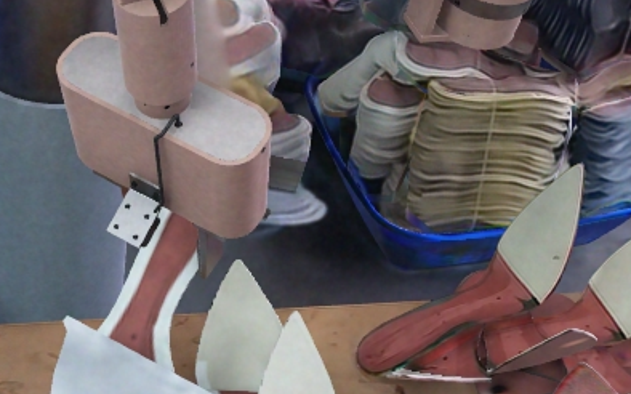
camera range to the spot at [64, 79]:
78.3 centimetres
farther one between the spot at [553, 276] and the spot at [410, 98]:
the spot at [410, 98]
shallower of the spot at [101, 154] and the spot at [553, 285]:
the spot at [101, 154]
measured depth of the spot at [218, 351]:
103.4 centimetres
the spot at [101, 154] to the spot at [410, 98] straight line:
125.8 centimetres
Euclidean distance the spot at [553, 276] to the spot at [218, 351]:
30.2 centimetres
